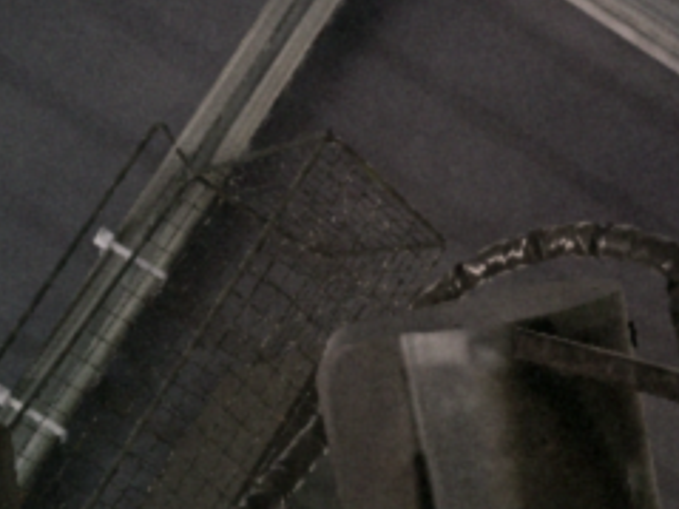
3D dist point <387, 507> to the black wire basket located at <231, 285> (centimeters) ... 33.3
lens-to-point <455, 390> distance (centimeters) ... 36.9
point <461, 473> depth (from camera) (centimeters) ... 37.1
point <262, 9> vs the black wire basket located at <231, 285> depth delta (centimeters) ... 20.9
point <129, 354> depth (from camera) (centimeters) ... 86.2
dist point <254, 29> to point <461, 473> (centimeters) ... 53.5
